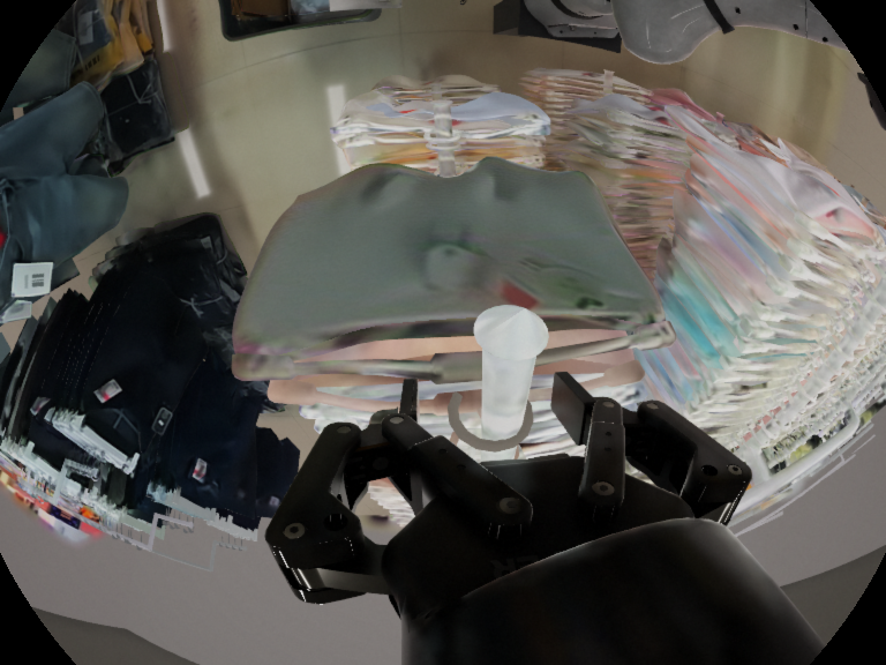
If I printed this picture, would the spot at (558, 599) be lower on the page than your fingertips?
Yes.
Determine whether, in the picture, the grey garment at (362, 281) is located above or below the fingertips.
In the picture, the grey garment at (362, 281) is above the fingertips.
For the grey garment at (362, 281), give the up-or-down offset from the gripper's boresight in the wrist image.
0.045 metres up relative to the gripper axis.
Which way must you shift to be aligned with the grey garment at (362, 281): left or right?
Left, as far as I can tell.
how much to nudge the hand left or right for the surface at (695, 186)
0.229 metres right, roughly.
